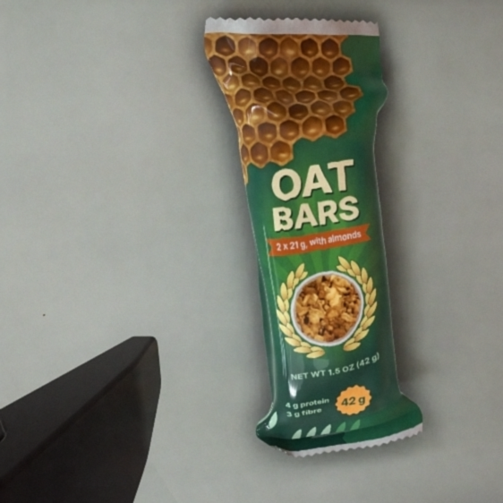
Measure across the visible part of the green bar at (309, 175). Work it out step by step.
True size ≈ 13.7 cm
Edge pixels: (289, 18), (346, 450)
Size in pixels = √((346 − 289)² + (450 − 18)²) = 436 px
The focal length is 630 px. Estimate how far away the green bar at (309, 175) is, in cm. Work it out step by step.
Depth = focal length × true size ÷ size in pixels = 630 × 13.7 ÷ 436 = 19.8 cm
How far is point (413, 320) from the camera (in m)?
0.224
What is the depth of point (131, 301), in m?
0.210
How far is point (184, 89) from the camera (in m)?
0.200
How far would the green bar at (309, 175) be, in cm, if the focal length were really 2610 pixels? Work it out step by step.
Depth = focal length × true size ÷ size in pixels = 2610 × 13.7 ÷ 436 = 82.0 cm
